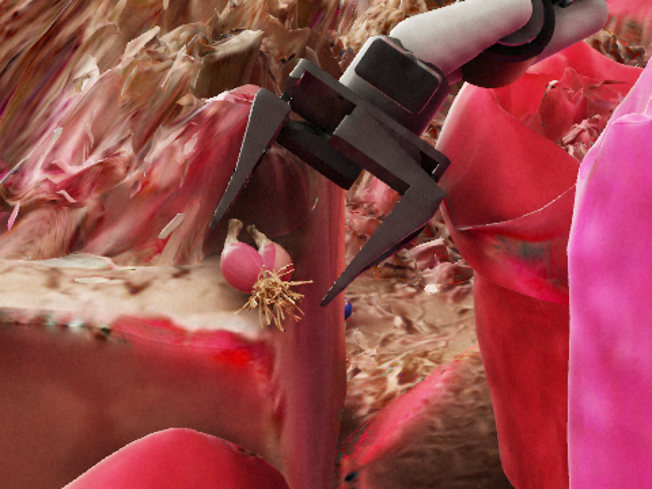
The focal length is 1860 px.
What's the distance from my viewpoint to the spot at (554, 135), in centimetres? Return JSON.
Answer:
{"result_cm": 133.4}
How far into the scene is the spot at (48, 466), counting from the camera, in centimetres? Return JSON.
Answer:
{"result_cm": 102.6}
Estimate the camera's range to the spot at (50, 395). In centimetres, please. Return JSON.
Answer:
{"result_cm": 100.9}
